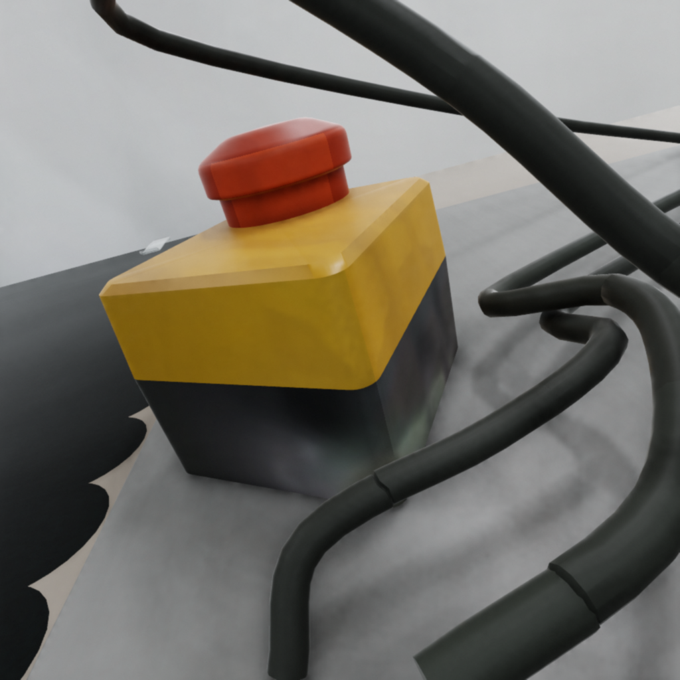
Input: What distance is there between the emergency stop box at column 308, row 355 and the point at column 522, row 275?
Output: about 0.091 meters
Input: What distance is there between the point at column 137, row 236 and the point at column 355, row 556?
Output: about 0.510 meters
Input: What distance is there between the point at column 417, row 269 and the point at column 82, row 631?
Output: about 0.111 meters
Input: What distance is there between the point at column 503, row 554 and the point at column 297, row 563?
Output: about 0.041 meters
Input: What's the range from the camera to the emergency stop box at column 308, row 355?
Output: about 0.085 meters
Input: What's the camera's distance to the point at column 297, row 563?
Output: about 0.072 meters
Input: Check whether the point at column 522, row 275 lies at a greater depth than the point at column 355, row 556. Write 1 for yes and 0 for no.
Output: 1
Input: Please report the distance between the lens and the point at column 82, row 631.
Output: about 0.092 meters
